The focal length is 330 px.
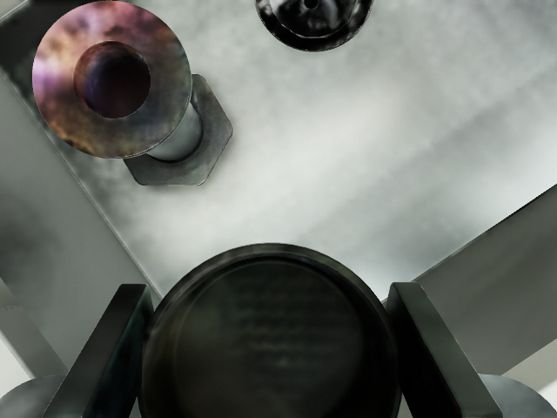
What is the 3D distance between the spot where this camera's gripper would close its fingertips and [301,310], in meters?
0.011

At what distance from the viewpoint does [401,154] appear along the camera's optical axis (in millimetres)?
321

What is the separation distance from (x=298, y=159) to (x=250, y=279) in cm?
22.9

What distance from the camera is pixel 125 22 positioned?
0.163 m

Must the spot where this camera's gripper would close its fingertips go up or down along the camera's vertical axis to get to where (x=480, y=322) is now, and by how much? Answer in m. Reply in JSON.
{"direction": "down", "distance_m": 0.050}

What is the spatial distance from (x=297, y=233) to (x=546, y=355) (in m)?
0.194

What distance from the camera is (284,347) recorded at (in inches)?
3.88

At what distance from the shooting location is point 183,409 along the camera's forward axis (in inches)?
3.79

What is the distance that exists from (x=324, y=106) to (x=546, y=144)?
0.217 meters

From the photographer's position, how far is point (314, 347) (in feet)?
0.325

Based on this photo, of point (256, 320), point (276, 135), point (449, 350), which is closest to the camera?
point (449, 350)

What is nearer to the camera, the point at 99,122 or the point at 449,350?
the point at 449,350

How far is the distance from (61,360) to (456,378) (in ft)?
0.609

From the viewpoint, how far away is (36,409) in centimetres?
5.8

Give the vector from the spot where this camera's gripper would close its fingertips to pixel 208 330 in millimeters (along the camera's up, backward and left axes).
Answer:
(-10, 3, 18)

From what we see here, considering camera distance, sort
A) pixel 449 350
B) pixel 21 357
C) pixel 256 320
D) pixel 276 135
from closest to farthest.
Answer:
pixel 449 350, pixel 256 320, pixel 21 357, pixel 276 135

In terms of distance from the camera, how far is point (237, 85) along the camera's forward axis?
310mm

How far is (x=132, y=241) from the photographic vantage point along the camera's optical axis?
12.08 inches

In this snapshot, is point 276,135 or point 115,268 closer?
point 115,268

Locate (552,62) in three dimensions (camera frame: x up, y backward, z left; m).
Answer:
(0.140, -0.325, -0.260)

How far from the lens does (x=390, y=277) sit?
12.76 inches

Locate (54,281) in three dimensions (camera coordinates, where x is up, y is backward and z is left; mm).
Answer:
(-45, -196, 138)

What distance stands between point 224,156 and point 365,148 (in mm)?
135

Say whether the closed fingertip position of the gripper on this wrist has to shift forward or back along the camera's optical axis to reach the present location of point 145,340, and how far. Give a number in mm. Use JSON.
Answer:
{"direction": "back", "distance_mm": 17}

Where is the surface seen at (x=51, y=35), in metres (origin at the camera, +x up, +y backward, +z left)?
(0.087, -0.160, 0.114)

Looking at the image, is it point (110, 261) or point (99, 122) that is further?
point (110, 261)
